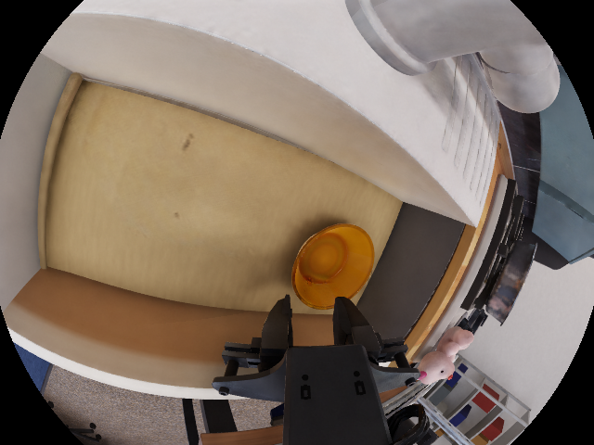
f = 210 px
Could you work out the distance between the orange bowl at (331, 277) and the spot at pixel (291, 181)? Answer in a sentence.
A straight line from the orange bowl at (331, 277) to the spot at pixel (291, 181) would be 10.1 centimeters long.

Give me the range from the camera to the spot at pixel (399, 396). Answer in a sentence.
Judging by eye, the spot at pixel (399, 396) is 24.1 centimeters from the camera.

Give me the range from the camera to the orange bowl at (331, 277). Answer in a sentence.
The orange bowl at (331, 277) appears at a camera distance of 19.9 centimeters.

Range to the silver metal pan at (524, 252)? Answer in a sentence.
The distance from the camera to the silver metal pan at (524, 252) is 11.7 centimeters.

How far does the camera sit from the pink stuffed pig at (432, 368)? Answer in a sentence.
In this image, the depth of the pink stuffed pig at (432, 368) is roughly 13.5 centimeters.

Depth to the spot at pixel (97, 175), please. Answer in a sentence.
From where the picture was taken, the spot at pixel (97, 175) is about 9.8 centimeters away.

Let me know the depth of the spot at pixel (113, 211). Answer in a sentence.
In this image, the depth of the spot at pixel (113, 211) is roughly 10.9 centimeters.

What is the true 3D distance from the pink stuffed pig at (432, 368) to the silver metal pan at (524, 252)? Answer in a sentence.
The estimated distance from the silver metal pan at (524, 252) to the pink stuffed pig at (432, 368) is 14.2 centimeters.

